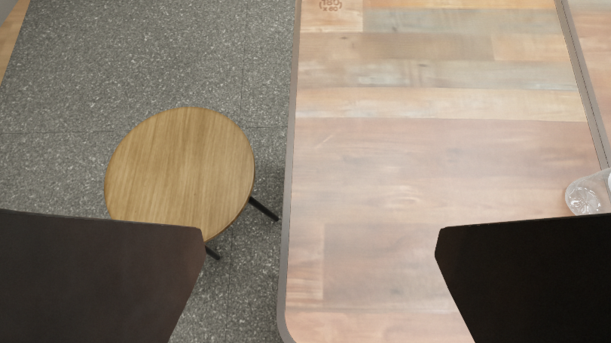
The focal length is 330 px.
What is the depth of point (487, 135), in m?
0.48
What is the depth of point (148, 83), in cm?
133.8
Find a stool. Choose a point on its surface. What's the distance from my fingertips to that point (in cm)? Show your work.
Where the fingertips would meet: at (320, 240), depth: about 10.3 cm
Stool: at (190, 156), depth: about 75.1 cm
Forward = object depth - fingertip depth = 75.1 - 10.3 = 64.8 cm
Right of the fingertips: about -29.3 cm
Down from the fingertips: about -3.3 cm
Distance = sqrt(forward^2 + right^2 + down^2) = sqrt(64.8^2 + (-29.3)^2 + (-3.3)^2) = 71.2 cm
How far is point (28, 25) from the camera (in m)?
1.45
